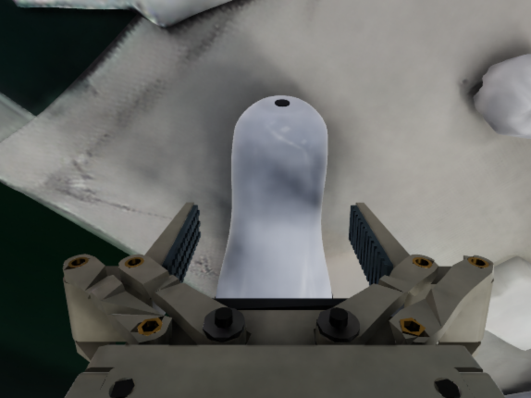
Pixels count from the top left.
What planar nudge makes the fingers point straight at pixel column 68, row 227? Left: 143 millimetres and down: 33 millimetres.
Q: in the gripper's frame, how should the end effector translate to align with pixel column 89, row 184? Left: 106 millimetres and up: 11 millimetres.
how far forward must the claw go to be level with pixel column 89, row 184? Roughly 11 millimetres.
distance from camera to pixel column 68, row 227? Roughly 241 millimetres.
